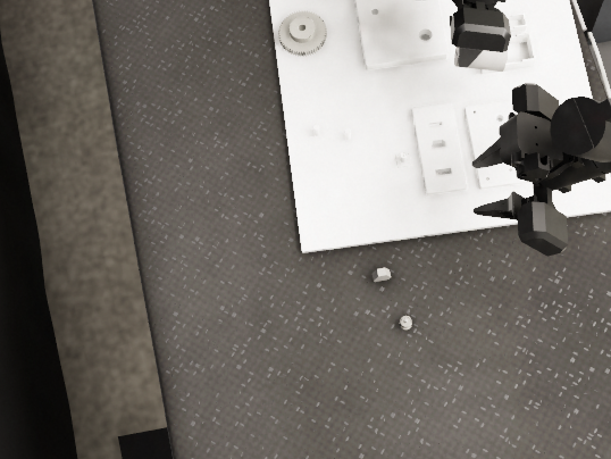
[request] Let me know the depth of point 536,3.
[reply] 1.41 m
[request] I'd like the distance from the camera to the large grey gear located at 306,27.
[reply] 1.40 m
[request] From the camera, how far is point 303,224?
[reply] 1.33 m
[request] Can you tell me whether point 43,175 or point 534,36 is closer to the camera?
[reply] point 534,36
